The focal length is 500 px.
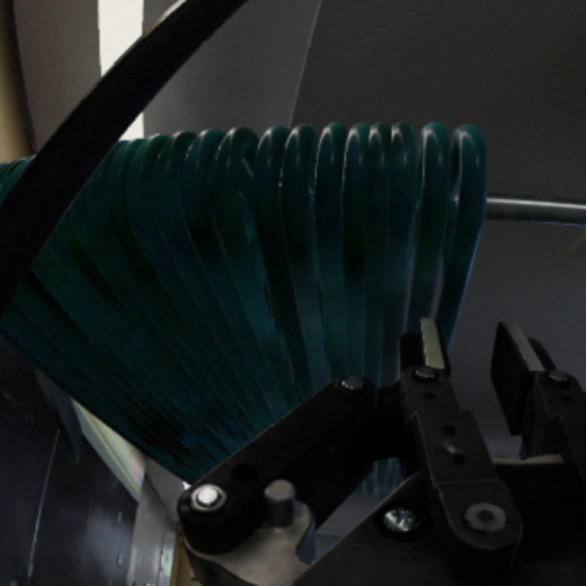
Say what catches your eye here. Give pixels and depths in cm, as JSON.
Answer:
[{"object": "dark teal hanger", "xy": [376, 275], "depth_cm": 16.9}]

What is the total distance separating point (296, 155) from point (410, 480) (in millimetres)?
103

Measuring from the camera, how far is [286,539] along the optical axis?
0.081 meters

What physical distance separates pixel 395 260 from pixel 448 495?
4.05 inches

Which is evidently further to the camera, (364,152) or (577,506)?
(364,152)

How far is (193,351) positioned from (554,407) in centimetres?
17.0

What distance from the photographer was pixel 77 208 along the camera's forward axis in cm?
16.7

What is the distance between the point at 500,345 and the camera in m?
0.149

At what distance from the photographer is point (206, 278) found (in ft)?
0.628

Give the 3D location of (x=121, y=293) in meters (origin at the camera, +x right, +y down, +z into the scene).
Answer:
(-0.071, -0.001, 0.199)

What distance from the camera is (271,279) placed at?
17.9 cm

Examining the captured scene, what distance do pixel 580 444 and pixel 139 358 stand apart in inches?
8.43

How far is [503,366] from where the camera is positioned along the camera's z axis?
0.143 m

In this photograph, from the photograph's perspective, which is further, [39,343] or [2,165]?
[39,343]

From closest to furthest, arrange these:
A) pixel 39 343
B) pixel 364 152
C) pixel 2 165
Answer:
pixel 364 152
pixel 2 165
pixel 39 343

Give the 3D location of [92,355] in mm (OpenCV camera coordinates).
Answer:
(-108, 30, 251)

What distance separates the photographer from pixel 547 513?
0.236 ft

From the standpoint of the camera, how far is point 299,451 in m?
0.094
